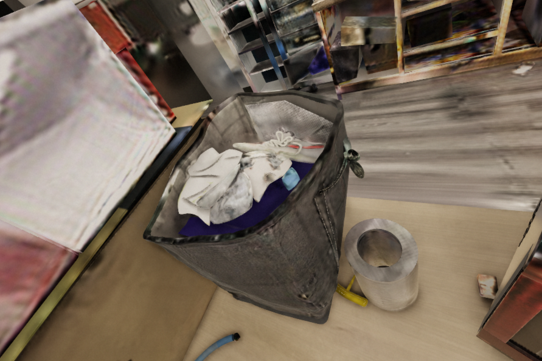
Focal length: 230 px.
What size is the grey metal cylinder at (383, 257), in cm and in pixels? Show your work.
Actual size ≈ 17.2 cm
Opposite edges: (366, 219), (407, 307)
Apparent size = √((407 - 366)² + (307 - 219)²) = 97 px
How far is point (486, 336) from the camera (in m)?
0.311
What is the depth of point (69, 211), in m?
0.352
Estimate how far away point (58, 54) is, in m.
0.334
